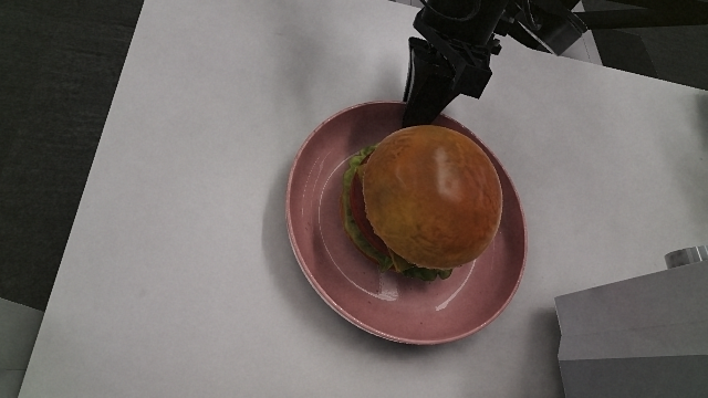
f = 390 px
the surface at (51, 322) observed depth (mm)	248
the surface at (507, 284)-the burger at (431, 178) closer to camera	burger at (431, 178)
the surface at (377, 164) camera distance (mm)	261
